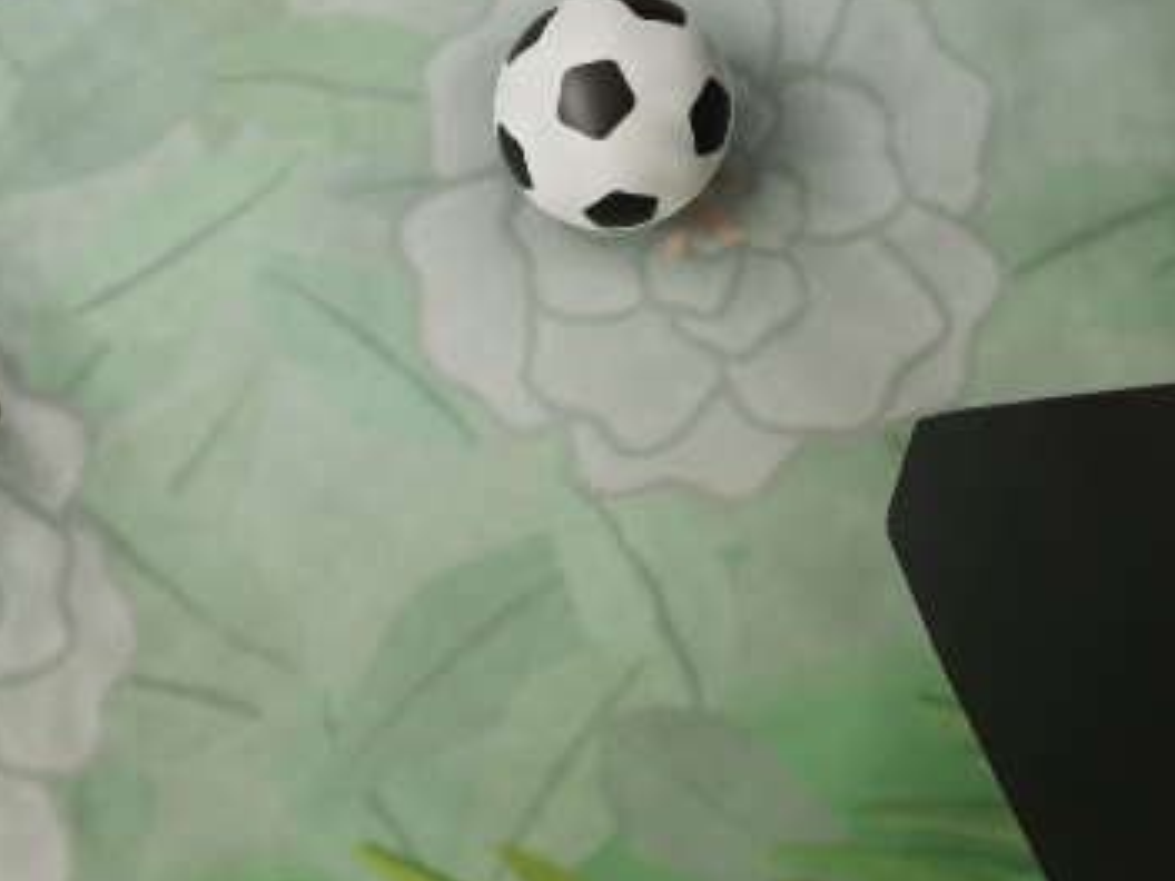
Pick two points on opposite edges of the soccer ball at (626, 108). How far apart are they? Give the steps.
Real size ≈ 3.4 cm
Endpoints: (494, 108), (734, 108)
Apparent size = 734 − 494 = 240 px
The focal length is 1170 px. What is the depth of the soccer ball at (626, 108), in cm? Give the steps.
Distance = focal length × real size / apparent size = 1170 × 3.4 / 240 = 16.6 cm
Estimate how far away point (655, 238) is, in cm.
19.1
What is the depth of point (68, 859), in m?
0.180
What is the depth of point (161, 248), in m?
0.191
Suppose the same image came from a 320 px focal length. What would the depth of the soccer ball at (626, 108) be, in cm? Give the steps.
Distance = focal length × real size / apparent size = 320 × 3.4 / 240 = 4.5 cm
